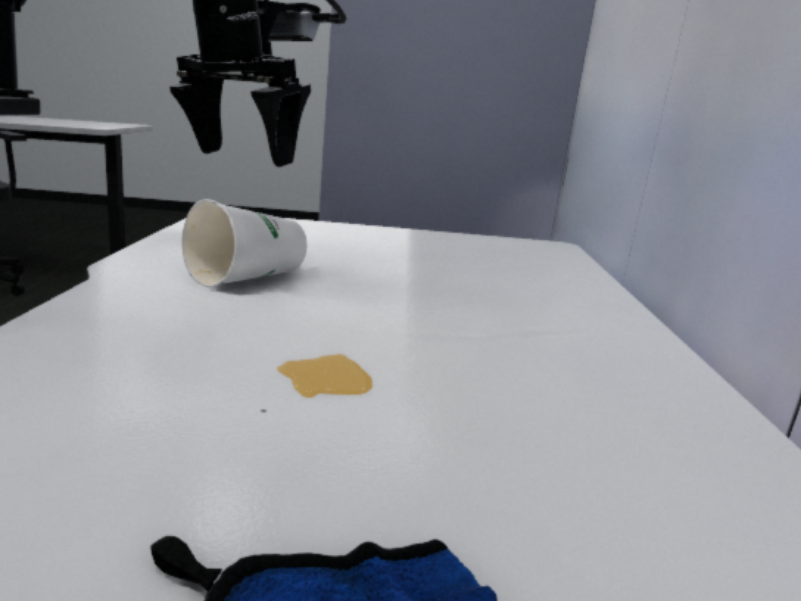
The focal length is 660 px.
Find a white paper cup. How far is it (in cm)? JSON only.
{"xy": [211, 262], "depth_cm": 71.1}
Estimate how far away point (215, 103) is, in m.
0.672
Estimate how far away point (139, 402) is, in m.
0.419
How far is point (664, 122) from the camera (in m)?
0.750
